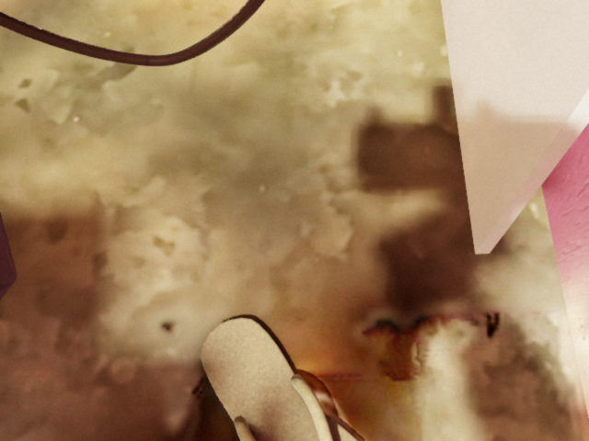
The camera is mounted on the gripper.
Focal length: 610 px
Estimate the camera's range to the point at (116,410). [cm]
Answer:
63.0 centimetres
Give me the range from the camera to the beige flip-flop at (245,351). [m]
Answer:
0.631 metres
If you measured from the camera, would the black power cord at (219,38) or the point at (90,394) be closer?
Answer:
the black power cord at (219,38)
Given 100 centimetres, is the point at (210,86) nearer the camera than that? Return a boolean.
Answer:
true
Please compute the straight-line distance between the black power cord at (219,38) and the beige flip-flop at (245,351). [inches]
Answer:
16.5 inches
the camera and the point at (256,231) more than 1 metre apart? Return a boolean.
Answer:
false
